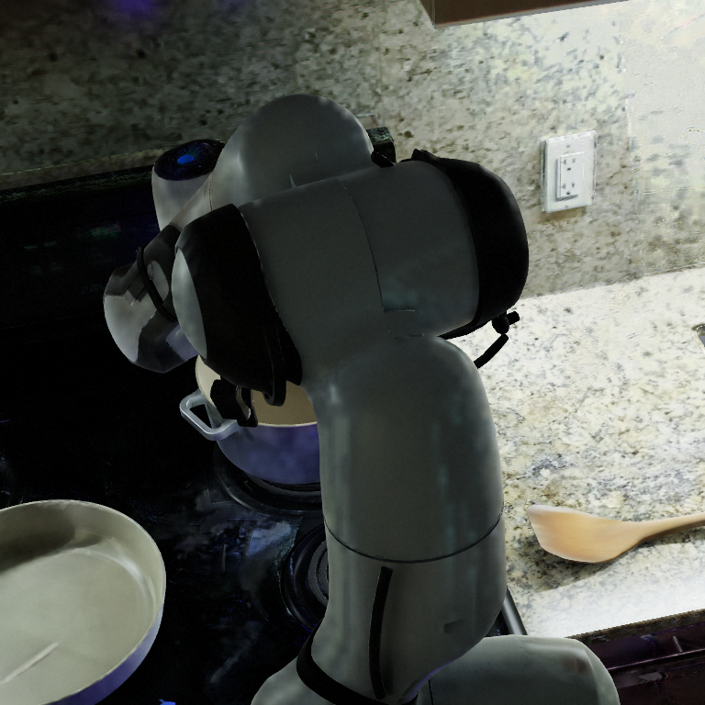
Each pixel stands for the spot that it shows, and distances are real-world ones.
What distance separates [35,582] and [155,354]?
471mm

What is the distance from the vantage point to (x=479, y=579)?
0.79m

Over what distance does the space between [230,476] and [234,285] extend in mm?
896

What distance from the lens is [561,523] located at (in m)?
1.57

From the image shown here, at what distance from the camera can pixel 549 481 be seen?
165.3 cm

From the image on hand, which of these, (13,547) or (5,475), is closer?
(13,547)

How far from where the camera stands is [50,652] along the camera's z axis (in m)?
1.41

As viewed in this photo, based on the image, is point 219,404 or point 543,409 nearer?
point 219,404

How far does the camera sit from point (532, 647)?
0.90 metres

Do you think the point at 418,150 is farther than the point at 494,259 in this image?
Yes

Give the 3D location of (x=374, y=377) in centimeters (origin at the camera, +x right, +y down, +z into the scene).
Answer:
(1.2, 1.4, 74.3)

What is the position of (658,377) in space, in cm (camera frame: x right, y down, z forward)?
(40.9, 3.4, 179.1)

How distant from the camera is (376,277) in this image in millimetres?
767

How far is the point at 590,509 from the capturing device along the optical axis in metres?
1.61

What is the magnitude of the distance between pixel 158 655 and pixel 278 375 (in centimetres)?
74.3

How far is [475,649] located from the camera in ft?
2.96

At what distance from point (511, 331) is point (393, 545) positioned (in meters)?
1.15
